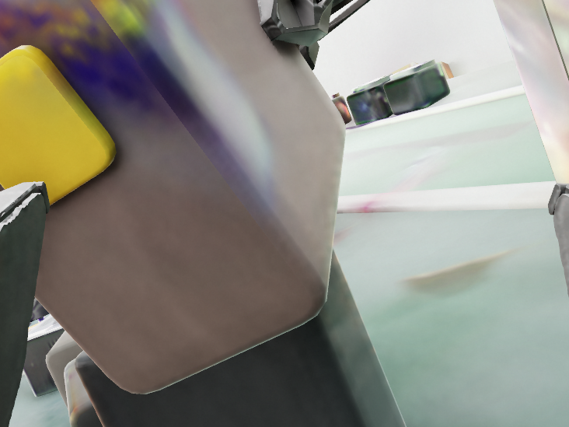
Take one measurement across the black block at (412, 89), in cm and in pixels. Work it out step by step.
Physical size ≈ 12.4 cm
Endpoints: (387, 99), (445, 77)
Size in pixels = √((445 − 387)² + (99 − 77)²) = 62 px
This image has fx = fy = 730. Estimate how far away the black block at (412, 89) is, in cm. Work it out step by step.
Depth = focal length × physical size ÷ size in pixels = 730 × 12.4 ÷ 62 = 146.0 cm
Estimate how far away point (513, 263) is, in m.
0.436
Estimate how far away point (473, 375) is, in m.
0.324
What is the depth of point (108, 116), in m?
0.130
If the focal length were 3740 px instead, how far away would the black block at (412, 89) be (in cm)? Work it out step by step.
Depth = focal length × physical size ÷ size in pixels = 3740 × 12.4 ÷ 62 = 748.0 cm
